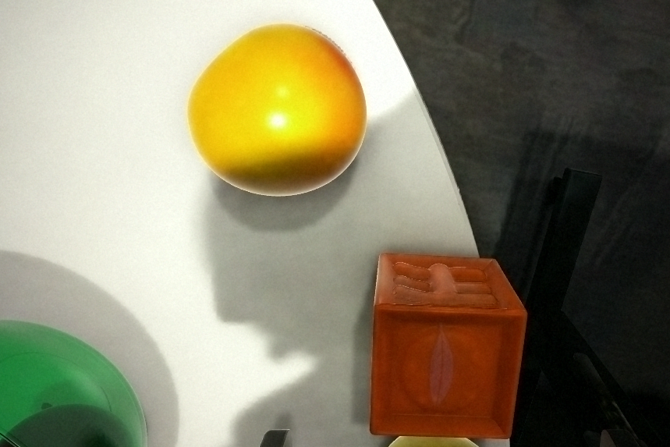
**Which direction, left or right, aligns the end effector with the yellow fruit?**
Left.

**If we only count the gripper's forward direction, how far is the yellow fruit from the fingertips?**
1.9 centimetres.

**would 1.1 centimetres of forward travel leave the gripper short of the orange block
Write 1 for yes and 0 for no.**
1

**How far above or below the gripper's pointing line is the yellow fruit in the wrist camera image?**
Up by 9.6 centimetres.

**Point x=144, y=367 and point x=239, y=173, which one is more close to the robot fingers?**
Point x=239, y=173.

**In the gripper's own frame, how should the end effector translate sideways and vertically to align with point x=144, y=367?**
Left by 13.6 centimetres, down by 2.7 centimetres.

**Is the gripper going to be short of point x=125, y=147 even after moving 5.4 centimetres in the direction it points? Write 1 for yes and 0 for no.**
1

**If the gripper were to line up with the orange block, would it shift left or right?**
Right.

